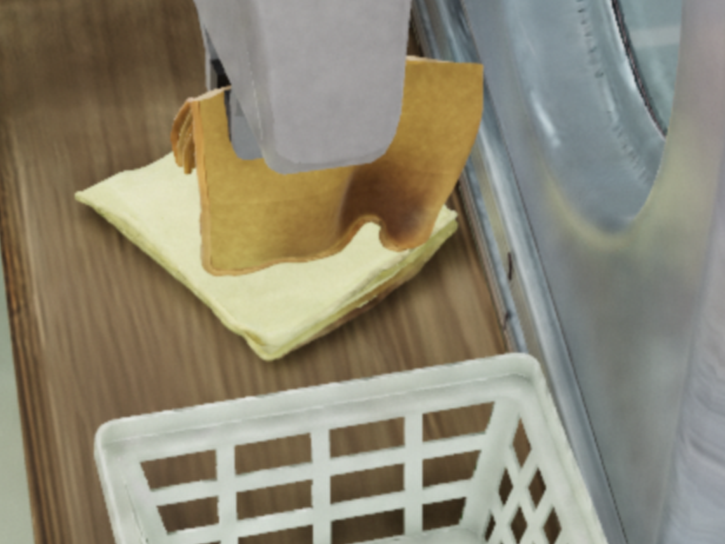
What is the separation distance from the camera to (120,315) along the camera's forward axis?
112.2 centimetres

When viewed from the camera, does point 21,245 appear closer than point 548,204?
No

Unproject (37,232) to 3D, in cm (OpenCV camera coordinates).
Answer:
(-11.8, -1.5, 114.8)

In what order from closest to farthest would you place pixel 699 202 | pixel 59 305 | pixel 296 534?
pixel 699 202 → pixel 296 534 → pixel 59 305

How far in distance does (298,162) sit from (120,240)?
0.892 feet

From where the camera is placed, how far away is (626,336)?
979 mm

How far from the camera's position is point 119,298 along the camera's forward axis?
1.127m

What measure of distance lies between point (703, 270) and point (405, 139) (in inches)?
6.46

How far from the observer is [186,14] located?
1231 mm

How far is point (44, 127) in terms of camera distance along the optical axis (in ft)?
3.889

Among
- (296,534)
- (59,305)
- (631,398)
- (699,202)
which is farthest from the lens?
(59,305)

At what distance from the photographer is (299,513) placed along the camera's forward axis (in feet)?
3.404

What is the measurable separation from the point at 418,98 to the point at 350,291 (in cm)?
12.9

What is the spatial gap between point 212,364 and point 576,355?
0.443 feet

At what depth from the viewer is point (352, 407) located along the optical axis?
1024 millimetres

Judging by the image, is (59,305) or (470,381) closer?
(470,381)

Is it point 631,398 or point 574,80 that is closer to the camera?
point 631,398

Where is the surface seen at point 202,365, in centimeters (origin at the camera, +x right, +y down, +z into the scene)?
(-5.6, 3.3, 110.7)

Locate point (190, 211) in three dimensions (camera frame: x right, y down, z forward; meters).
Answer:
(-0.062, -0.022, 1.146)

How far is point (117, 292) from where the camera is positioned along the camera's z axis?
1129 millimetres

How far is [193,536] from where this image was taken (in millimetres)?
1032

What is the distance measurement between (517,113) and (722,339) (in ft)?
0.757

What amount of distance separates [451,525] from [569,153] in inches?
5.18
